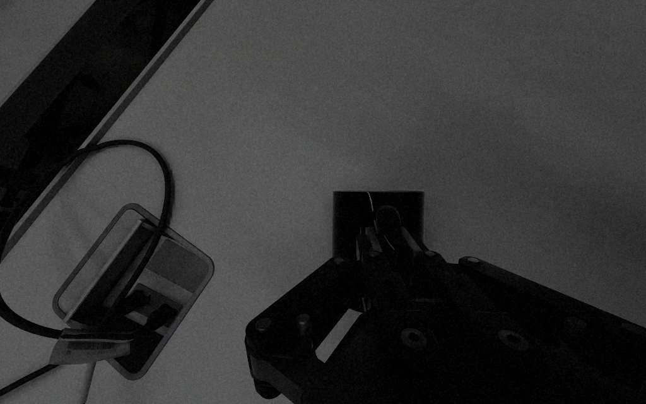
Measured from the camera, the farther of point (362, 332) and point (137, 395) is point (137, 395).
Comparing point (427, 172) and point (347, 23), the smaller distance from the camera belongs to point (427, 172).
Looking at point (267, 310) and point (477, 252), the camera sits closer to point (267, 310).
Between point (477, 252) and point (347, 23), the distance is 0.353 m.
Point (137, 395) lies at a distance from point (36, 325) of about 0.130 m.
